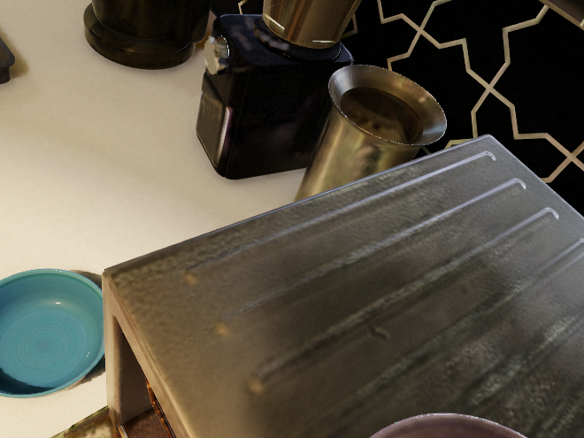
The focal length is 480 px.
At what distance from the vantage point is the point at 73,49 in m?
0.703

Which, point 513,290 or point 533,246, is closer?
point 513,290

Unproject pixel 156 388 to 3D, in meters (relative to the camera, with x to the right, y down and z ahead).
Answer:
(-0.054, 0.067, 0.190)

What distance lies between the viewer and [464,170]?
0.324 metres

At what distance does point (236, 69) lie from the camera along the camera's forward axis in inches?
19.82

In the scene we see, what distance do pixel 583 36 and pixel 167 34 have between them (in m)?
0.540

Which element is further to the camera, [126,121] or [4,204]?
[126,121]

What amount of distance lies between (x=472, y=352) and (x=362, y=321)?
0.057 m

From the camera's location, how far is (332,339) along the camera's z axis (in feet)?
0.698

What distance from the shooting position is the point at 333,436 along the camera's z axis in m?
0.186

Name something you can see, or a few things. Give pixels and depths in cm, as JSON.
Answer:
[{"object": "teal bowl", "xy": [49, 323], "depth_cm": 43.6}]

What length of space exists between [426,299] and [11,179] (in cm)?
48.3

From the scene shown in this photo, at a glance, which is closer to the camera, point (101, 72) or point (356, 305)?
point (356, 305)

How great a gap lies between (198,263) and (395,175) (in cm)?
14.3

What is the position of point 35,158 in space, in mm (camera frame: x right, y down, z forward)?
(-298, -70, 558)

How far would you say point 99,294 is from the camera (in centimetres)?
43.0

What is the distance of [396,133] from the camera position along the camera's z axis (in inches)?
22.20

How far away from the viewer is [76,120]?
614 millimetres
